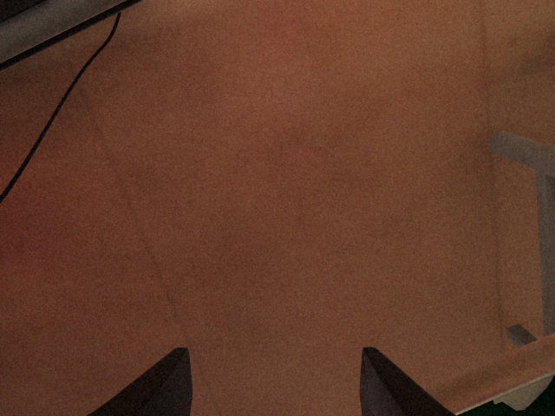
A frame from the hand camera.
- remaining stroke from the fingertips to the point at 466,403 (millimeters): 123
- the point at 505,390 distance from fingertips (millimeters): 220
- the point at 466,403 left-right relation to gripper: right
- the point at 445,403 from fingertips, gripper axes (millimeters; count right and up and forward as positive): (98, -134, 126)
